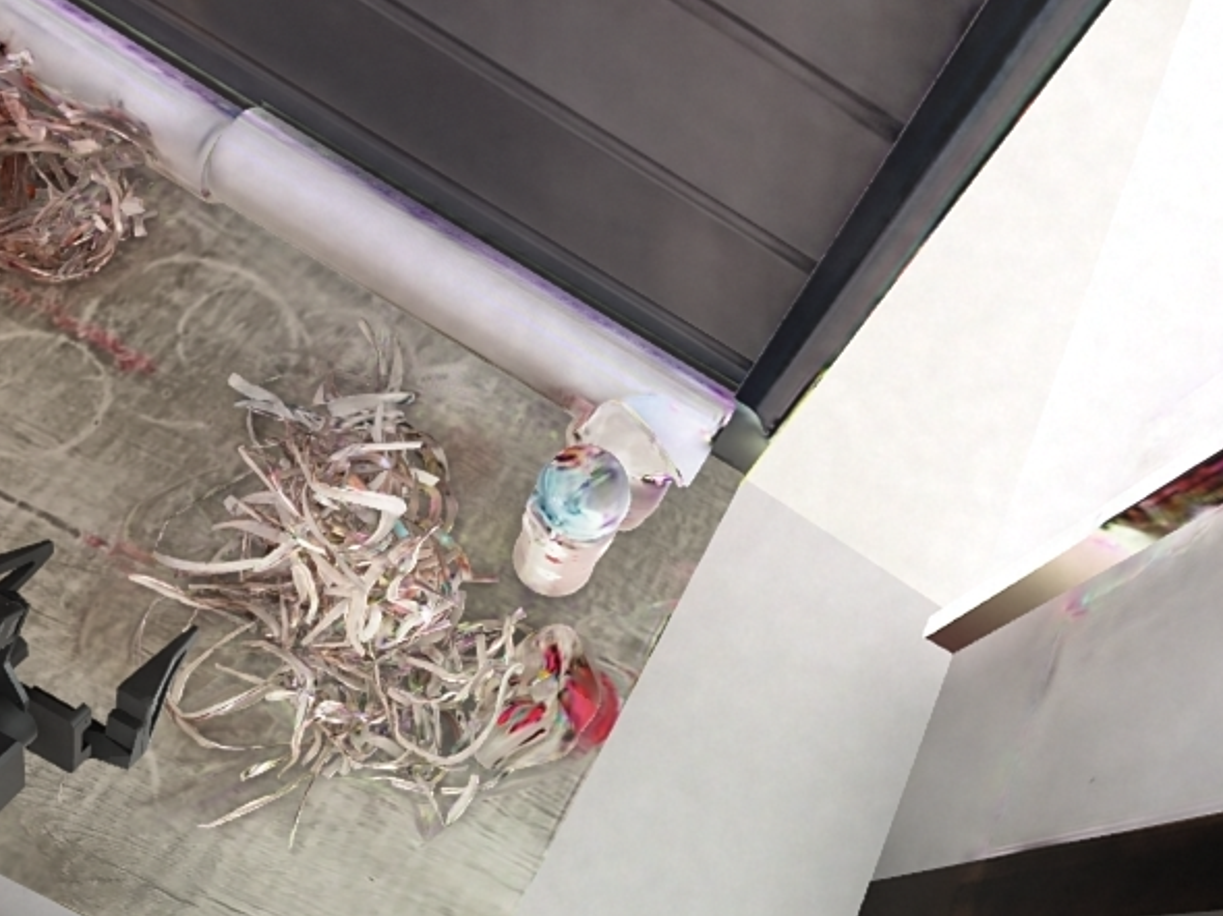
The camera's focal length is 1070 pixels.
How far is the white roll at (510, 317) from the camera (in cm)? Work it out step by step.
Physical span ≈ 50.7 cm
Endpoints: (218, 139), (715, 442)
Span in the image = √((715 - 218)² + (442 - 139)²) = 582 px
Distance = focal length × physical span / span in the image = 1070 × 50.7 / 582 = 93.2 cm
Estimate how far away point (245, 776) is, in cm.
81.7
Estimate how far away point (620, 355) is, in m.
0.968
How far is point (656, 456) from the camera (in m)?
0.924
